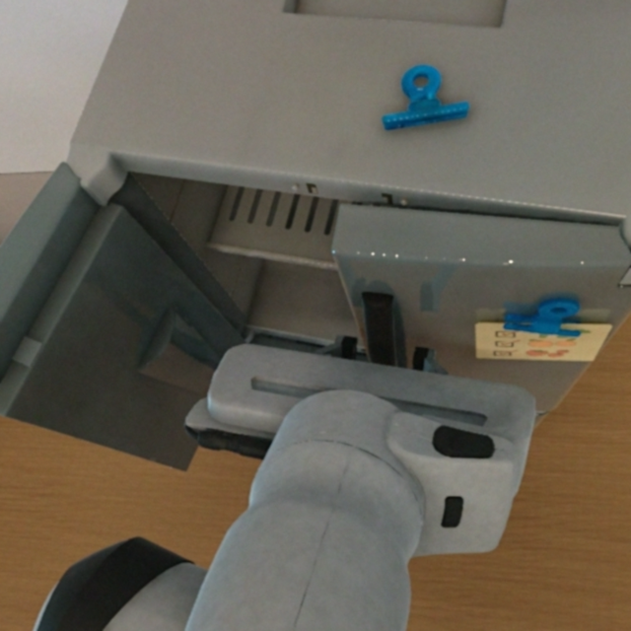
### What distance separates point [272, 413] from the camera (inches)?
About 14.7 inches.

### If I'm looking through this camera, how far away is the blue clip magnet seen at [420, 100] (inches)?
About 15.5 inches.

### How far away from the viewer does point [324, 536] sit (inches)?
About 10.1 inches.

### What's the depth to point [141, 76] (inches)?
About 17.3 inches.

